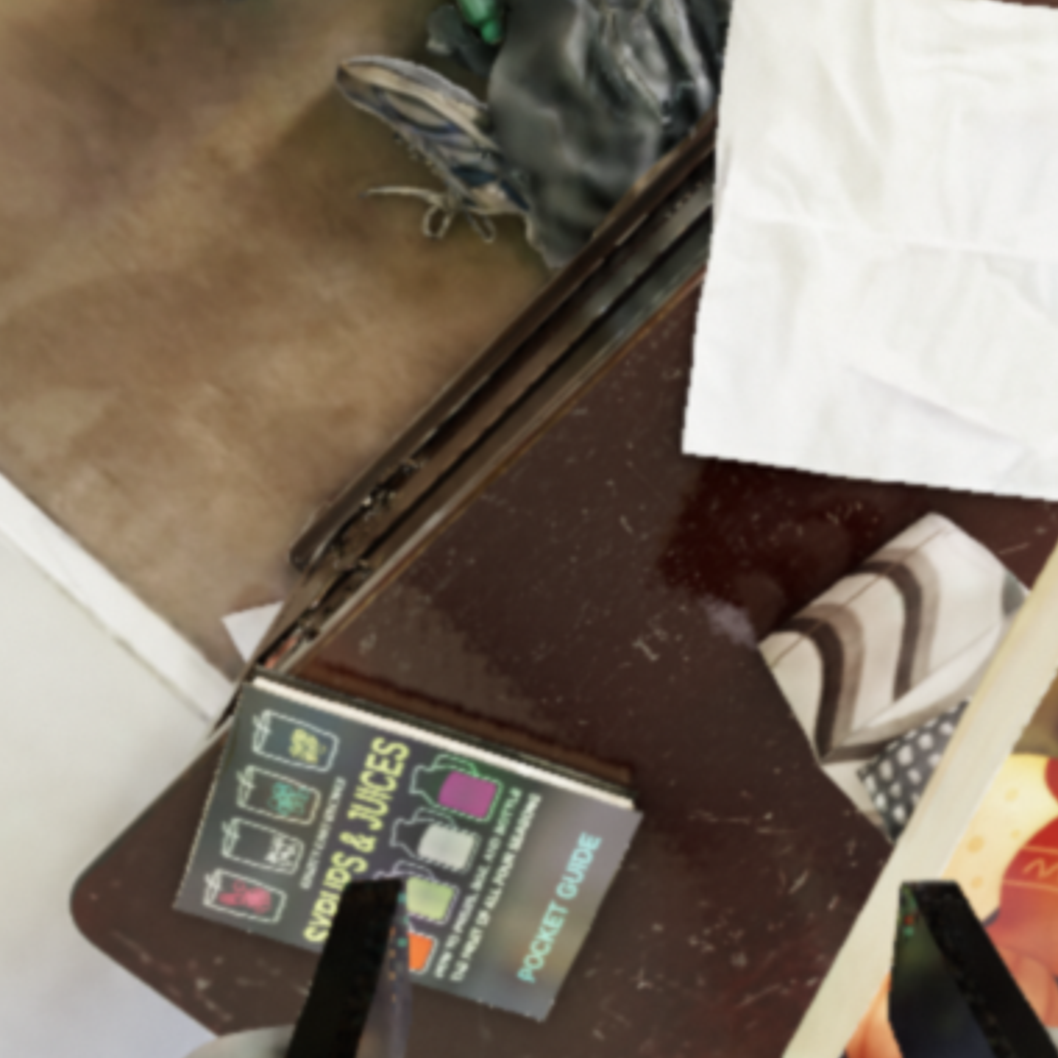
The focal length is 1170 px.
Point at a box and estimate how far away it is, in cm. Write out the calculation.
Position in the image: (861, 636)
Edges: (816, 754), (1004, 565)
Size in pixels = √((1004 − 816)² + (754 − 565)²) = 267 px
Actual size ≈ 11.5 cm
Depth = focal length × actual size / size in pixels = 1170 × 11.5 / 267 = 50.4 cm
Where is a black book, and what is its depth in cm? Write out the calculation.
Position in the image: (488, 900)
Edges: (211, 785), (598, 906)
Size in pixels = √((598 − 211)² + (906 − 785)²) = 405 px
Actual size ≈ 21.6 cm
Depth = focal length × actual size / size in pixels = 1170 × 21.6 / 405 = 62.4 cm
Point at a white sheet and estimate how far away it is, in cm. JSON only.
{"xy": [992, 185], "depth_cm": 53.1}
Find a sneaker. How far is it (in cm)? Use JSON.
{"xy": [469, 171], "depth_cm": 117.5}
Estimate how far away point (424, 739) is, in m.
0.62
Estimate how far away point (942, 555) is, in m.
0.55
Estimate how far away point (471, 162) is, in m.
1.17
